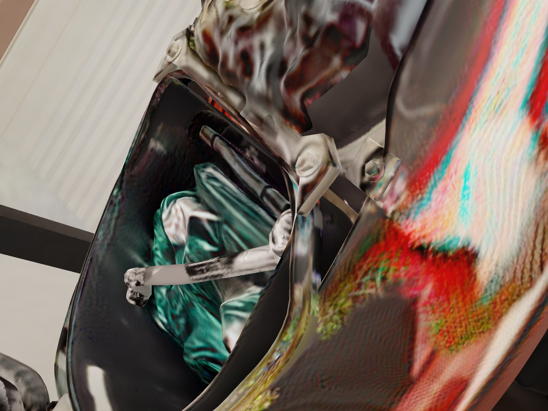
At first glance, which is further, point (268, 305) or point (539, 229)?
point (268, 305)

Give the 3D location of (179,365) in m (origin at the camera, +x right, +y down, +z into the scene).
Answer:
(-0.077, 0.131, 0.511)

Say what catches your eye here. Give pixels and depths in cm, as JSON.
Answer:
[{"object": "silver metal rod", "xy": [277, 239], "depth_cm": 31.0}]

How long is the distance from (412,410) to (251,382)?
0.336ft

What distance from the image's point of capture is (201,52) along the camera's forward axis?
15.95 inches

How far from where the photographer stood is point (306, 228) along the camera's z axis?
0.964 feet

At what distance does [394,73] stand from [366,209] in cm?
6.2

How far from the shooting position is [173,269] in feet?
1.351

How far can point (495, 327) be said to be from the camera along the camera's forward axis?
0.315 metres

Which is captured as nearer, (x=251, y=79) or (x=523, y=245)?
(x=523, y=245)

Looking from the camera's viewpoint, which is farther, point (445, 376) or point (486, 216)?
point (445, 376)

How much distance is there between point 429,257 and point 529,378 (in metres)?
0.315

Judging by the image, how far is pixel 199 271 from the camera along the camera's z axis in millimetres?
391

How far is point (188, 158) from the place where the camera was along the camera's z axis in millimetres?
494

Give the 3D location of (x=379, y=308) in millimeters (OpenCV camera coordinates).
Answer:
(51, 50, 303)

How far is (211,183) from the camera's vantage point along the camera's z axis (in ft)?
1.332

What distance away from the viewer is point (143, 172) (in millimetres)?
483
